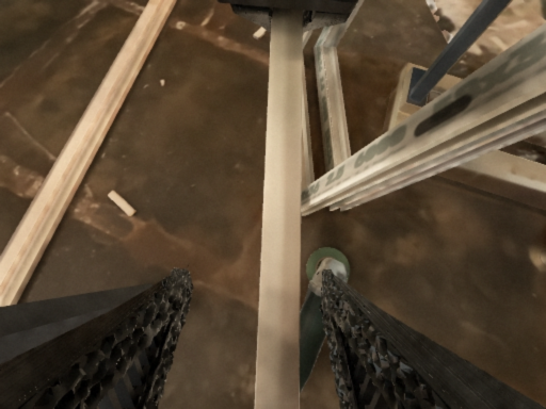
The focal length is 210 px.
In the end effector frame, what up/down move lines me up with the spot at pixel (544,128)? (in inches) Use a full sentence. Measured in the wrist cam image, the spot at pixel (544,128)'s vertical distance from the end effector's aim line is 2.2 in up.
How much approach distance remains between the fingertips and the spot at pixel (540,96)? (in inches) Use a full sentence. The approach depth from the fingertips to the spot at pixel (540,96) is about 4.3 in.
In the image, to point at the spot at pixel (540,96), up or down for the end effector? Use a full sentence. Seen from the hand camera, aiming at the spot at pixel (540,96) calls for a shift up.
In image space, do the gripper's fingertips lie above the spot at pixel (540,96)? No.
